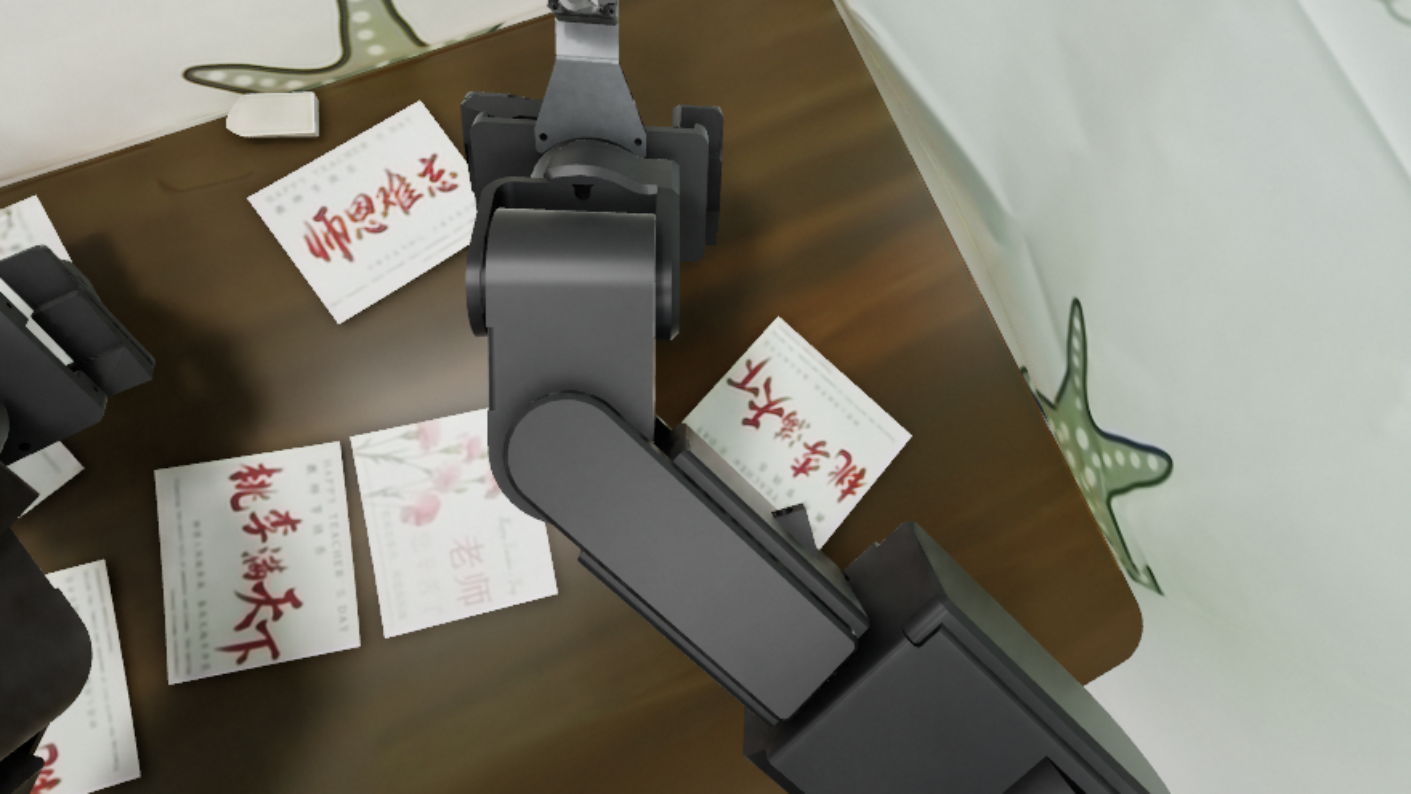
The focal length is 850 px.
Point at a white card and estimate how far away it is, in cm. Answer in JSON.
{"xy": [430, 506], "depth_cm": 47.2}
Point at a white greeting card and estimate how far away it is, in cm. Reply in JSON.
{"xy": [230, 557], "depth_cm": 45.0}
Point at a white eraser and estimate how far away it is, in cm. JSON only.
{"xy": [302, 108], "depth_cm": 49.2}
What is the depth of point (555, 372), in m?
0.30
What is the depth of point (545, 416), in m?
0.29
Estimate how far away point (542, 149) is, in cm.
37.2
